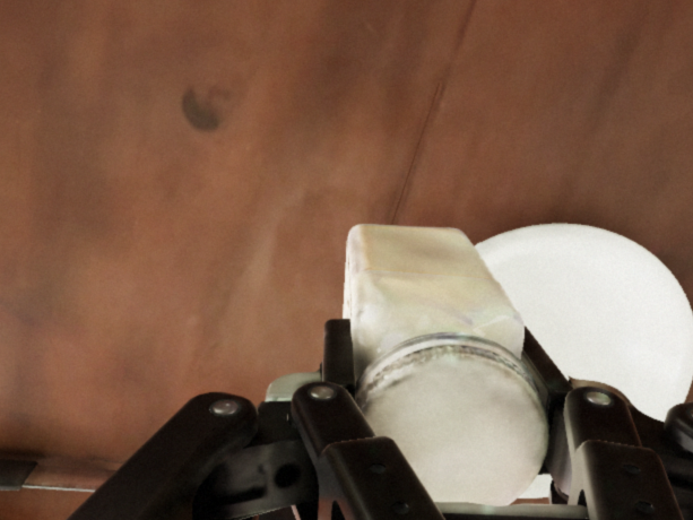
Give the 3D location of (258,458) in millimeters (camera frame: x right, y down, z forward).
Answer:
(-16, 37, 116)

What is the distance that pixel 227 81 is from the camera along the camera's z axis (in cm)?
27.0

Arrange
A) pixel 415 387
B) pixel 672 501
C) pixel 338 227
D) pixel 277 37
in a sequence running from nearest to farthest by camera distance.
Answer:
1. pixel 672 501
2. pixel 415 387
3. pixel 277 37
4. pixel 338 227

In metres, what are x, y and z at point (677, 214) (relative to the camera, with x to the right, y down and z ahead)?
(0.155, -0.021, 0.294)

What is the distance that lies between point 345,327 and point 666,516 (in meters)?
0.086

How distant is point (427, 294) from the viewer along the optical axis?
157 millimetres

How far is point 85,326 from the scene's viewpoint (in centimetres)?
30.6

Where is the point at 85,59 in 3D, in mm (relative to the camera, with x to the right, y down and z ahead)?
(-111, -85, 266)

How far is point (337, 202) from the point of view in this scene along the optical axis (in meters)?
0.289

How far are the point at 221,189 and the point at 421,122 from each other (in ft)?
0.311

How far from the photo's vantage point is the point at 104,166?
281mm

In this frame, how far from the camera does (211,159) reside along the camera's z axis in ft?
0.922

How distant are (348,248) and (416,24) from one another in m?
0.114

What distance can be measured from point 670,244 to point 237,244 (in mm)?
205

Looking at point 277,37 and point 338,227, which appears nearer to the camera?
point 277,37

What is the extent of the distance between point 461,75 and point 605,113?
0.067 metres

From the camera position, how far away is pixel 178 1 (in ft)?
0.852

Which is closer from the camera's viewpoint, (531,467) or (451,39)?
(531,467)

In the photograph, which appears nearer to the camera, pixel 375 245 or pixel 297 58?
pixel 375 245

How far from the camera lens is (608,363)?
12.11 inches

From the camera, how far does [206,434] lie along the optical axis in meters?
0.109

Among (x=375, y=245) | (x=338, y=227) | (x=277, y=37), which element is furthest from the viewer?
(x=338, y=227)
